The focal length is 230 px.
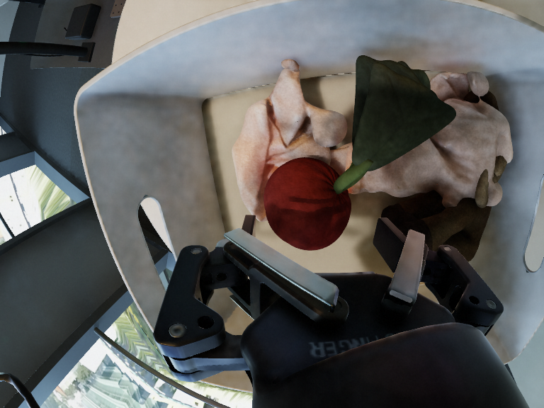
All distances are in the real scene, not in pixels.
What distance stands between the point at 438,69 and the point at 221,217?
1.011ft

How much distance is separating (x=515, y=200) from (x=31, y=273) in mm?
2094

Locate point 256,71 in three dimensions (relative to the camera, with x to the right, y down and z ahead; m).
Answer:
(-0.013, -0.109, 0.171)

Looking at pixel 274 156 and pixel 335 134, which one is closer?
pixel 335 134

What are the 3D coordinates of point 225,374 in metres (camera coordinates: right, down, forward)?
(-0.050, 0.182, 0.201)

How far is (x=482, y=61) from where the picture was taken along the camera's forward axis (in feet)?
0.386

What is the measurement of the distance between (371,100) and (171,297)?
0.442 ft

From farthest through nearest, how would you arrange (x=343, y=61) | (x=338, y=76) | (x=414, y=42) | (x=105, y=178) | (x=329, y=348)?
(x=338, y=76)
(x=343, y=61)
(x=105, y=178)
(x=414, y=42)
(x=329, y=348)

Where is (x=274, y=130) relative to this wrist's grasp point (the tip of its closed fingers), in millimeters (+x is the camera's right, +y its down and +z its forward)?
(-30, -74, 20)

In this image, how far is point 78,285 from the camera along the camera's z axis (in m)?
1.115

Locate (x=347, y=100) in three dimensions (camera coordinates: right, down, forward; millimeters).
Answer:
(78, -106, 217)

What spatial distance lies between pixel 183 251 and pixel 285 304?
54 mm

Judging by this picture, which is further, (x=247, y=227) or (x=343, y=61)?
(x=343, y=61)

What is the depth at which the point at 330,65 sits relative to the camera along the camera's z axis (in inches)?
6.87

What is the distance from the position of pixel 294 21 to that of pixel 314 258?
0.257 m

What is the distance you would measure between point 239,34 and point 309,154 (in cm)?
12.6

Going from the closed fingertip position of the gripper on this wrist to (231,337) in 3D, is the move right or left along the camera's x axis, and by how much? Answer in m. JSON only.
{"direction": "left", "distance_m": 0.046}

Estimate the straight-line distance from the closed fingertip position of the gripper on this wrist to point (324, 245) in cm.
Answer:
2.4

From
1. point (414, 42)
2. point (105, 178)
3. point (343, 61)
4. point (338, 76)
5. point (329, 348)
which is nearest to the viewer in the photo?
point (329, 348)

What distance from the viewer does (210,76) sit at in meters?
0.162

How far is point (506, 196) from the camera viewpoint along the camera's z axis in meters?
0.164

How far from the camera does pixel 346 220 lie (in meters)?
0.182

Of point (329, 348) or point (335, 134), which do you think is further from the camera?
point (335, 134)

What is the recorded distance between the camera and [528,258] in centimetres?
21.7

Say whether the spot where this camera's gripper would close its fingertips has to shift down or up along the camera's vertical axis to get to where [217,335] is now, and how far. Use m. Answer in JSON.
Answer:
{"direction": "down", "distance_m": 0.028}

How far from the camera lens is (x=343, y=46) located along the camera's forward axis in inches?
5.03

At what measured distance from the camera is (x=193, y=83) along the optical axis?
17.4cm
